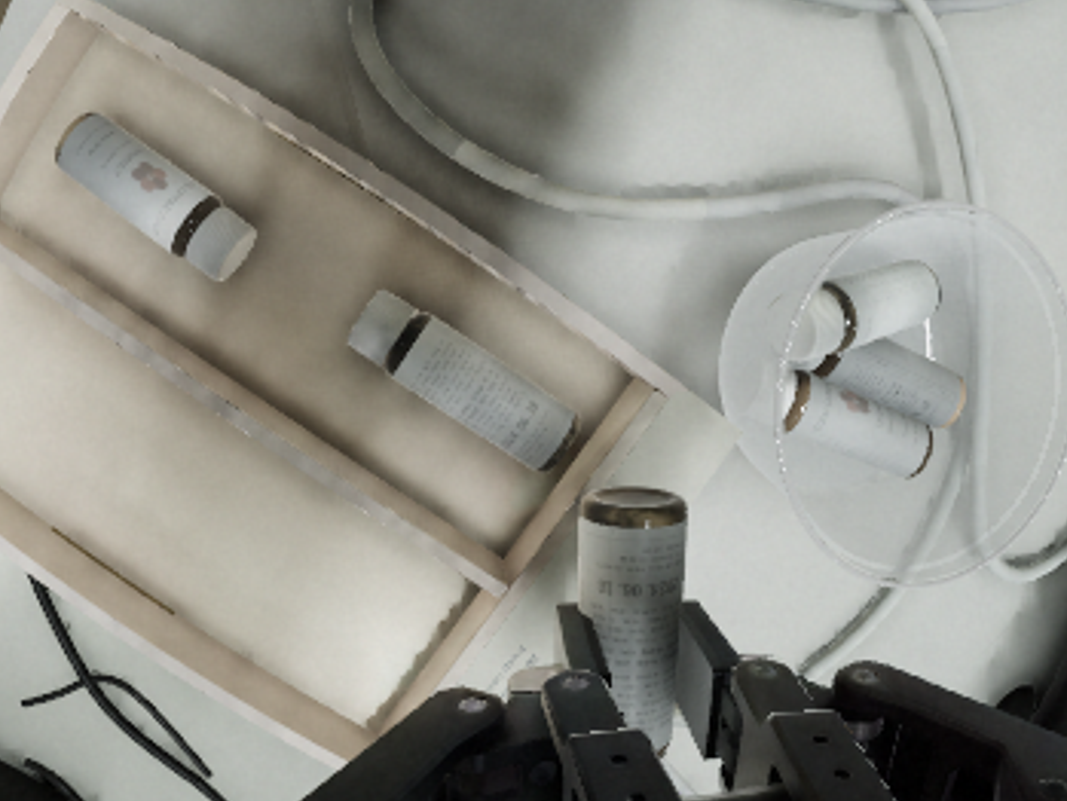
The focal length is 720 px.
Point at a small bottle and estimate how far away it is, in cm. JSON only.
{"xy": [395, 328], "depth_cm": 21.5}
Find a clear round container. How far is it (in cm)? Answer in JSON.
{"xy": [943, 530], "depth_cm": 22.0}
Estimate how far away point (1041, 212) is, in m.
0.236
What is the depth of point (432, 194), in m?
0.228
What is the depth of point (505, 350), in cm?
24.3
